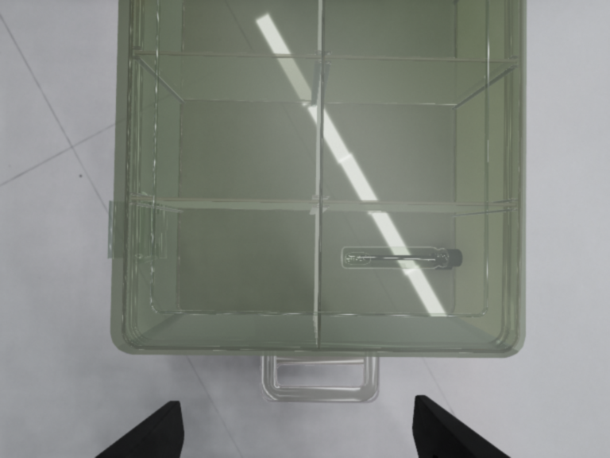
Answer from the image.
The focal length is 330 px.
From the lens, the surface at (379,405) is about 14.8cm away.
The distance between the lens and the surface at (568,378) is 15.0cm.
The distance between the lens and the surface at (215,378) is 14.7cm.
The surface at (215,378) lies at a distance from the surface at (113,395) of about 4.6cm.
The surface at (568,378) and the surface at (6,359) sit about 25.1cm from each other.
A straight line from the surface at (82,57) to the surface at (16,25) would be 3.3cm long.
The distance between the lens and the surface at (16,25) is 14.9cm.
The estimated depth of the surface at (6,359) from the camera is 14.6cm.
